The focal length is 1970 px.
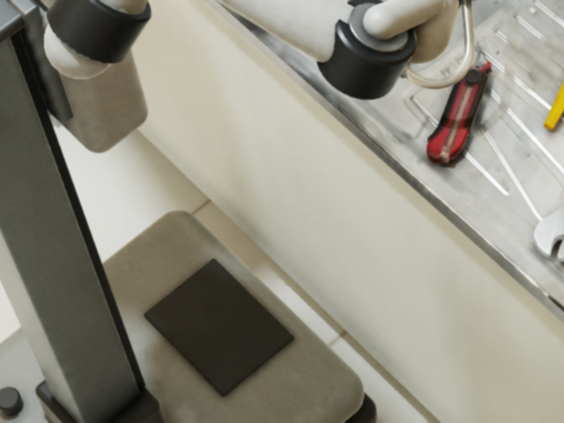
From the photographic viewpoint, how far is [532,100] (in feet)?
8.193

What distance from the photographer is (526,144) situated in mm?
2462

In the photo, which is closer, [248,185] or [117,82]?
[117,82]

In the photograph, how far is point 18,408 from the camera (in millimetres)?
3044

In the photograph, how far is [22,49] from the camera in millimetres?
2215

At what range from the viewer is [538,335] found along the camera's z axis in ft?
8.222

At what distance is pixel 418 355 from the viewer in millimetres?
2968

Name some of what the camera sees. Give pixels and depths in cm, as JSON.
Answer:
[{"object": "curved metal spout pipe", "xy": [415, 79], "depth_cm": 238.4}]

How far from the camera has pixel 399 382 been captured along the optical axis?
10.627 ft

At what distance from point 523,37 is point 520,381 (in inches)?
18.64

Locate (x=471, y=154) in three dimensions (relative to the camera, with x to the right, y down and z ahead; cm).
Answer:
(23.8, -7.1, 246.1)

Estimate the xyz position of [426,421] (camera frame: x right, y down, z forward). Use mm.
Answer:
(234, 342, 3199)

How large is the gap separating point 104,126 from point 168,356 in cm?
80.6

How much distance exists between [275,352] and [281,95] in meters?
0.518

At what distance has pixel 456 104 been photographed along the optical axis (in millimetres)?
2479

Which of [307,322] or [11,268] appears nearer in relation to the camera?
[11,268]

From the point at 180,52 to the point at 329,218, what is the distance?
0.341m

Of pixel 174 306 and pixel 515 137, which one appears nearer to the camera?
pixel 515 137
